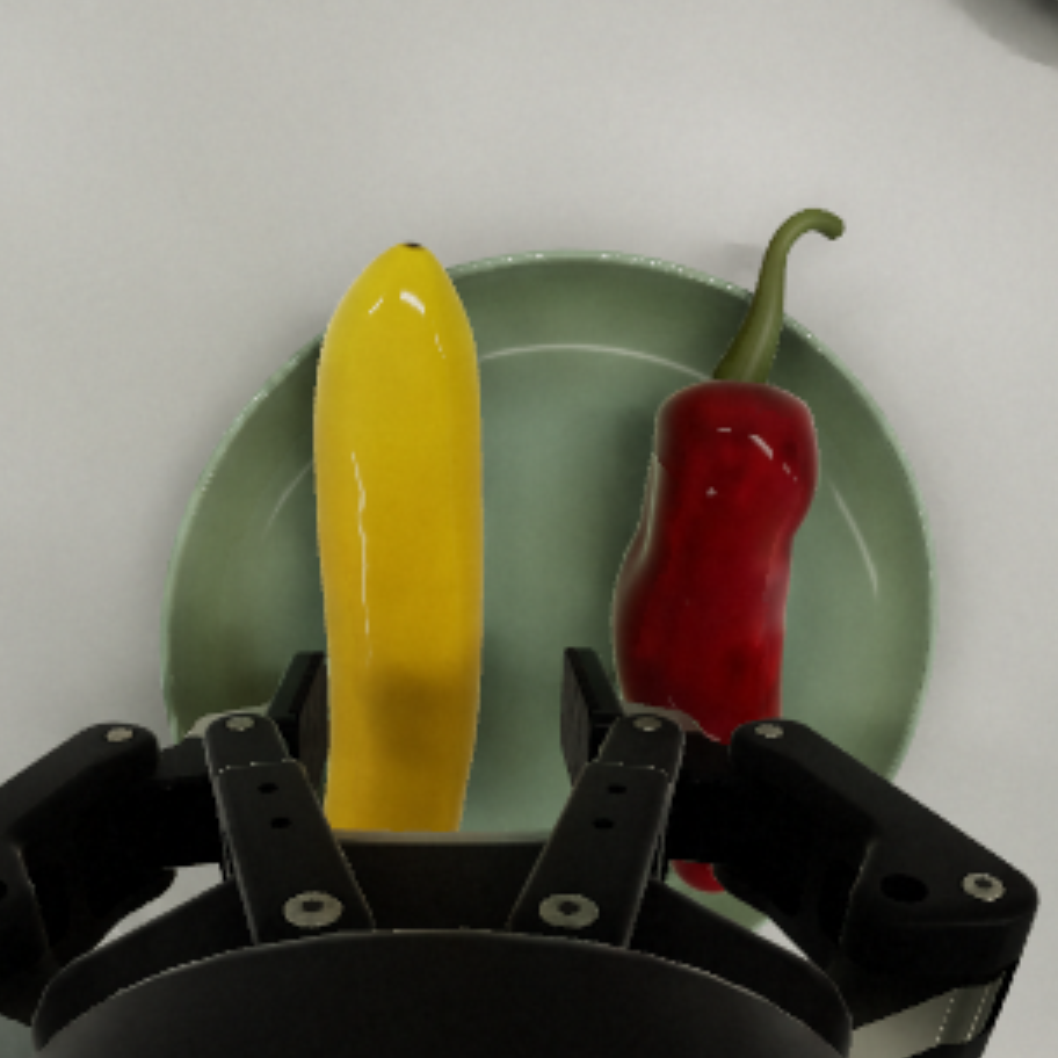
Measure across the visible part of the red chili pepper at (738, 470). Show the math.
True span ≈ 3.7 cm
Endpoints: (651, 457), (817, 483)
Apparent span = √((817 - 651)² + (483 - 457)²) = 168 px
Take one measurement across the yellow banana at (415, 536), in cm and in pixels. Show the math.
True span ≈ 3.6 cm
Endpoints: (317, 539), (483, 534)
Apparent span = √((483 - 317)² + (539 - 534)²) = 166 px
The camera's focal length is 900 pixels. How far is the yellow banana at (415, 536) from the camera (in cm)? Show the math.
Distance = focal length · true span / apparent span = 900 · 3.6 / 166 = 19.5 cm
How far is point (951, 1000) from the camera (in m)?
0.083
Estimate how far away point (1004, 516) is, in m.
0.233
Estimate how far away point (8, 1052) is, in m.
0.082
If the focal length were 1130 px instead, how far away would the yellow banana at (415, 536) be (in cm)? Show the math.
Distance = focal length · true span / apparent span = 1130 · 3.6 / 166 = 24.5 cm
